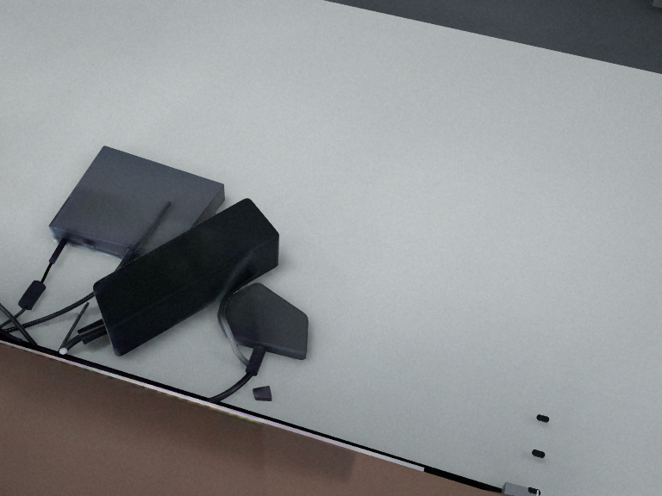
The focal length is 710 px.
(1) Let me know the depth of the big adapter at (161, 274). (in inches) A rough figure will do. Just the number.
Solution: 29
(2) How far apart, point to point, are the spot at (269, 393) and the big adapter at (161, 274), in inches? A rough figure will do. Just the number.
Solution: 7
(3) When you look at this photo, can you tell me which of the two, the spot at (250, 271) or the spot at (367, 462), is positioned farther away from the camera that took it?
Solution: spot at (250, 271)
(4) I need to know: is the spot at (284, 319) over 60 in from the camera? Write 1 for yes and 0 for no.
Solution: 0
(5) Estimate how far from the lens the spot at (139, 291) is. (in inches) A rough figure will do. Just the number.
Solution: 29
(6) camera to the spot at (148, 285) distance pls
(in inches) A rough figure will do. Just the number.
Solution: 29
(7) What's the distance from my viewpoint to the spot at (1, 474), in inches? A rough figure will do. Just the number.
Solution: 25
